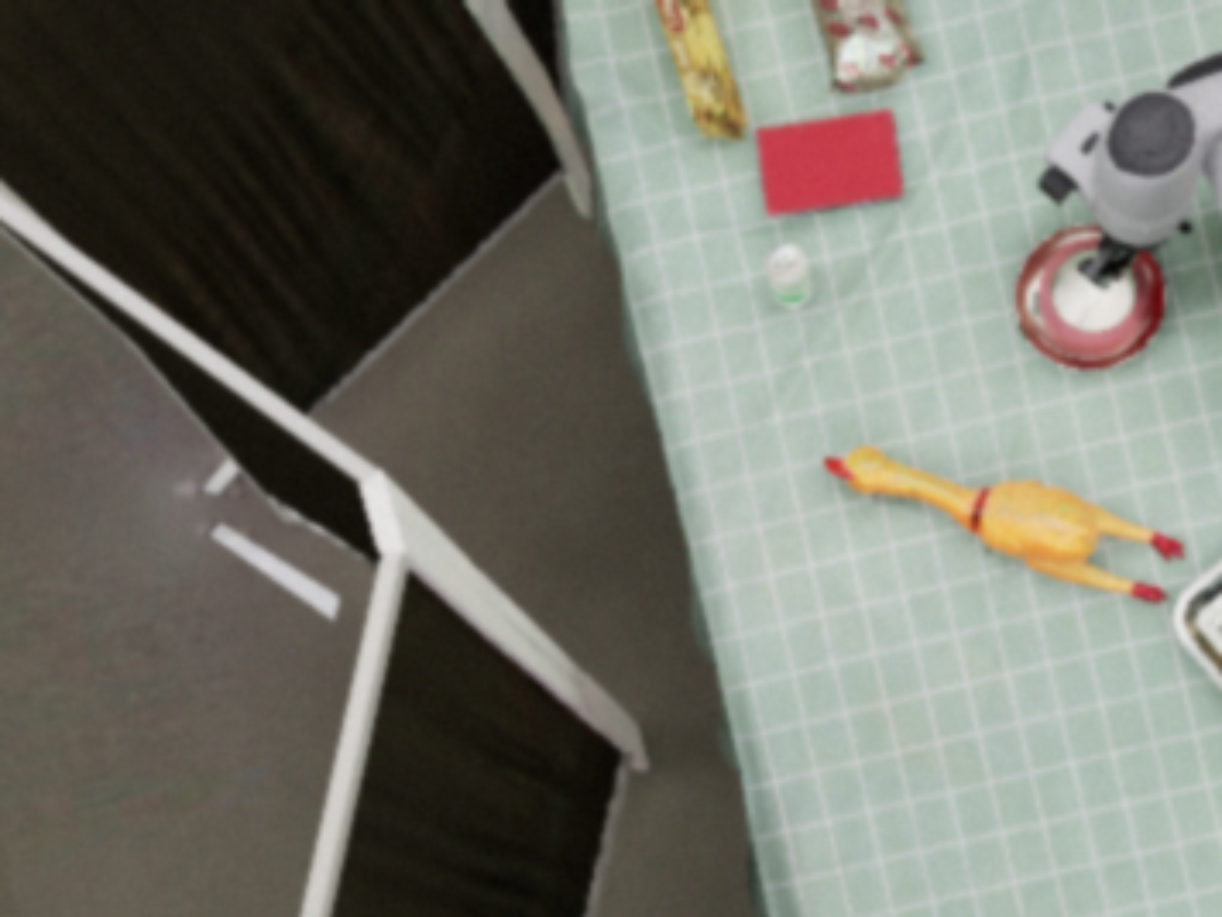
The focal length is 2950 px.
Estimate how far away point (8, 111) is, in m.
2.258
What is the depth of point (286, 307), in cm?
304.5
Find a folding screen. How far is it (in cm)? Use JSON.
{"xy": [279, 170], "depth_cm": 278.6}
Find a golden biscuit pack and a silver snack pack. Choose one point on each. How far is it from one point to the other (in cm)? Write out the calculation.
Golden biscuit pack: pixel (725, 101), depth ≈ 276.6 cm
Silver snack pack: pixel (877, 32), depth ≈ 276.5 cm
Difference across the image ≈ 15.5 cm
Depth difference = 276.6 - 276.5 = 0.1 cm
Straight-line distance = √(difference across the image² + depth difference²) = √(15.5² + 0.1²) = 15.5 cm
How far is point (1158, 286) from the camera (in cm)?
274.4
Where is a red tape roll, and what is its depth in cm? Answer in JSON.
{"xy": [1069, 334], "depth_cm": 271.1}
